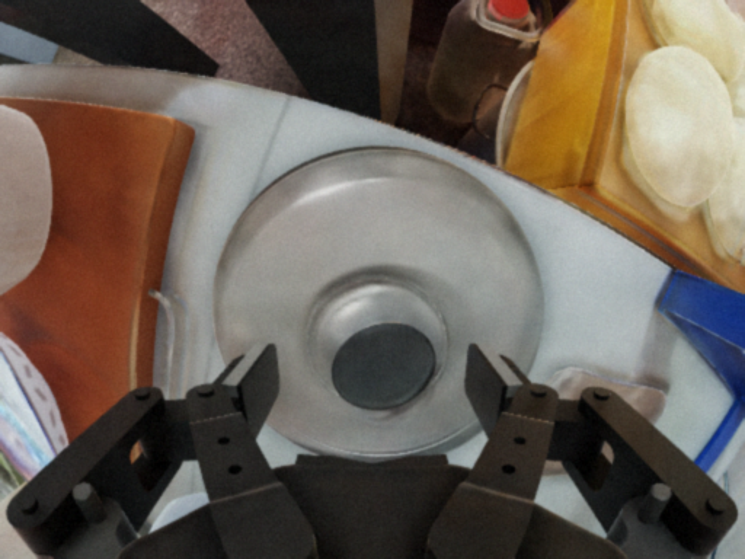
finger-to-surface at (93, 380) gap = 21 centimeters
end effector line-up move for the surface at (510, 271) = right 7 centimeters; up 3 centimeters
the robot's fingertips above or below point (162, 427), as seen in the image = above
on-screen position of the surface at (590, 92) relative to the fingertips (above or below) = above
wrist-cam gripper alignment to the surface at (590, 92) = right 21 centimeters; up 18 centimeters
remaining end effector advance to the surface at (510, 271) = 4 centimeters
